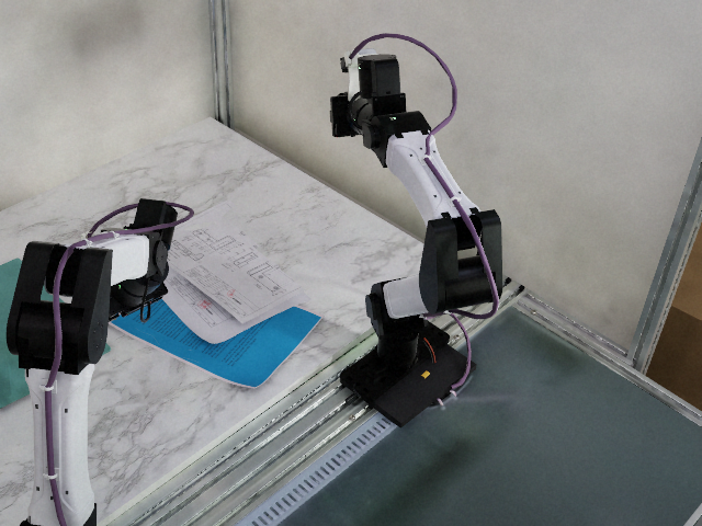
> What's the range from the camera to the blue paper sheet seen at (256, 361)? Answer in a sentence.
I'd say 149 centimeters.
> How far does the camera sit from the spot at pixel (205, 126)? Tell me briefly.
203 centimeters.
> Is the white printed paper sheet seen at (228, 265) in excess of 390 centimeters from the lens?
No.
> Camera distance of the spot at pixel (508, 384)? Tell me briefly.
148 centimeters from the camera.
